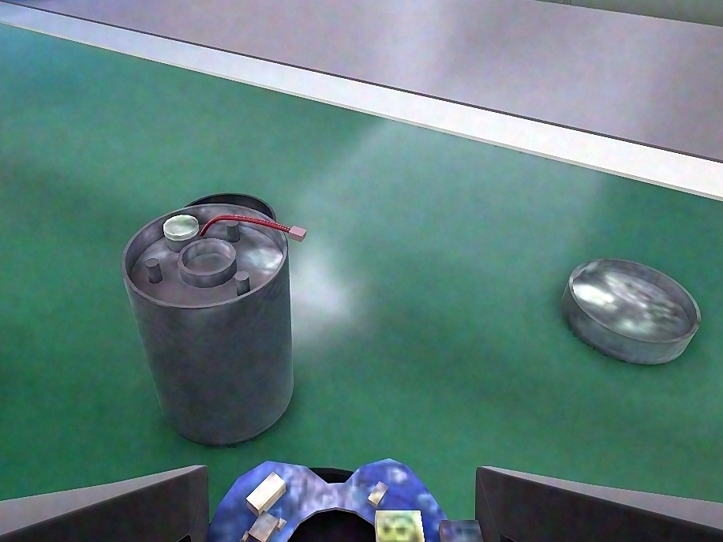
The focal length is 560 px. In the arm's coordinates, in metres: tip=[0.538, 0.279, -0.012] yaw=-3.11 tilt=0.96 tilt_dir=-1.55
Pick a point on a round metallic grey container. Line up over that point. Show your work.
Round metallic grey container: at (628, 293)
Going straight down, the gripper lands: below the image
Error right in the image ≈ 0.156 m
Error up in the image ≈ 0.152 m
Image right, in the arm's axes = (cos(yaw), sin(yaw)) = (cos(-3.11), sin(-3.11)) = (-1.000, -0.032)
Image up, in the arm's axes = (-sin(yaw), cos(yaw)) = (0.032, -1.000)
Move = error right * image right + error up * image up = 0.156 * (-1.000, -0.032) + 0.152 * (0.032, -1.000) = (-0.151, -0.157) m
Target = tip + move = (0.538, 0.279) + (-0.151, -0.157) = (0.387, 0.122) m
Length of the move = sqrt((-0.151)^2 + (-0.157)^2) = 0.218 m
Lined up before the move (within 0.02 m)? 0.218 >= 0.02, so no
